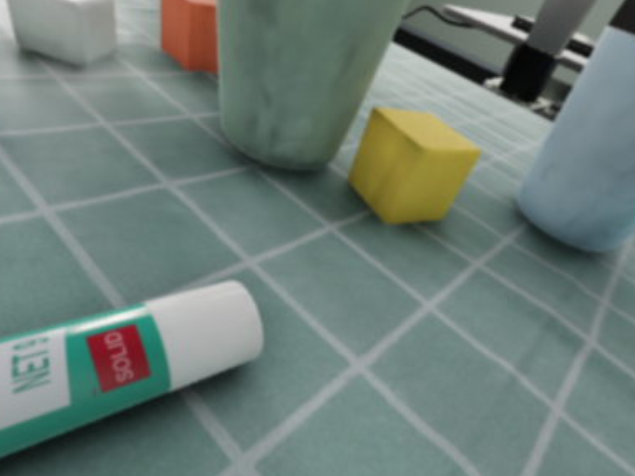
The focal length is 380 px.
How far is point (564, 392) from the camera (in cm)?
11.7
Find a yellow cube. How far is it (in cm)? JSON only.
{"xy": [421, 176], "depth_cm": 14.7}
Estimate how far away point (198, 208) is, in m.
0.132
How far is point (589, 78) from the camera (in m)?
0.164
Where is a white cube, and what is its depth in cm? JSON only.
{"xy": [68, 22], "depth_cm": 17.3}
